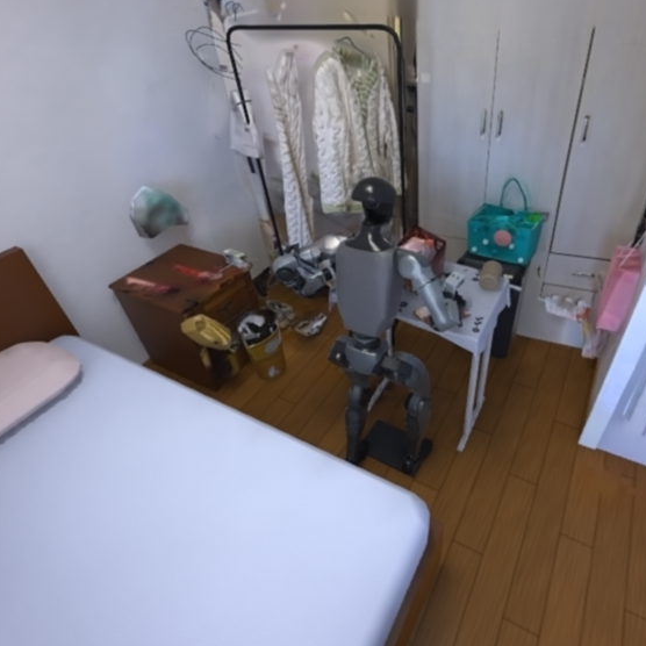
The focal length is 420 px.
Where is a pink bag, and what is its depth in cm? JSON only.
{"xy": [616, 286], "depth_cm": 165.1}
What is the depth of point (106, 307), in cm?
220.6
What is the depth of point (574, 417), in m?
2.053
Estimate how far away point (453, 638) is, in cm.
139.8
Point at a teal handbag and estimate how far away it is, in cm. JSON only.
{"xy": [516, 236], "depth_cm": 195.5}
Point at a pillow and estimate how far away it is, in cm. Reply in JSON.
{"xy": [22, 371], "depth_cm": 159.6}
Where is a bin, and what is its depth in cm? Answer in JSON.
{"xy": [260, 351], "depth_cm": 218.6}
